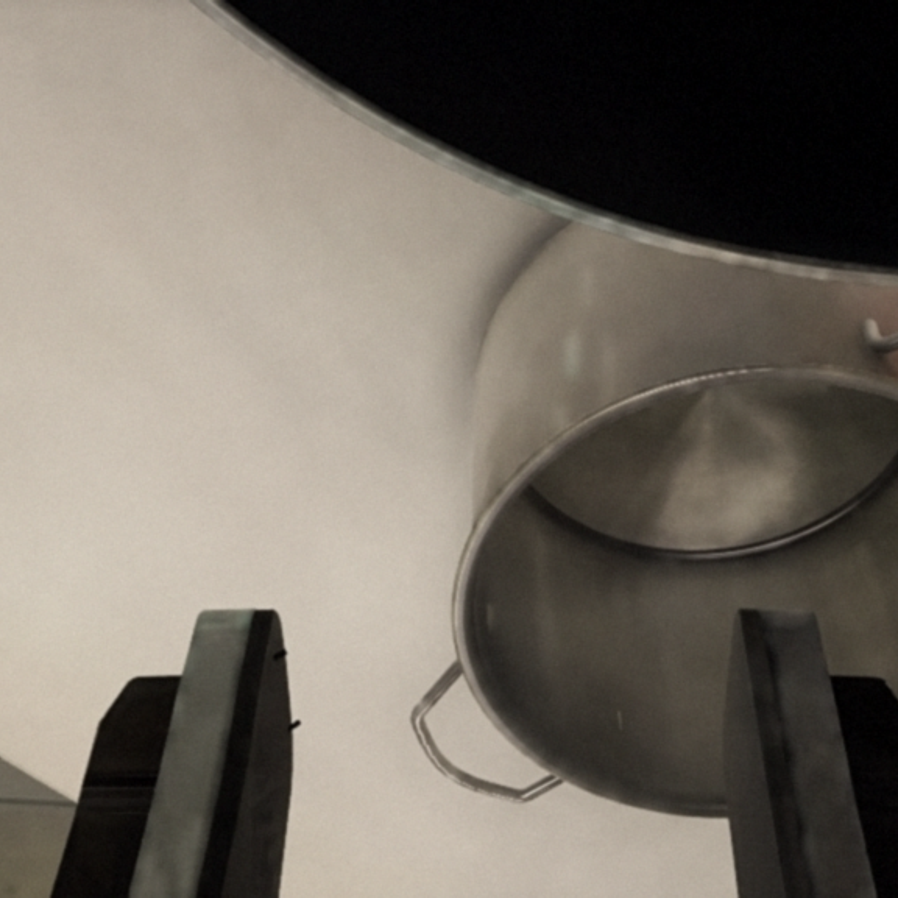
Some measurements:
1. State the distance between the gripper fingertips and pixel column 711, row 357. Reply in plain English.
Straight-line range from the fingertips to pixel column 711, row 357: 10.7 centimetres.
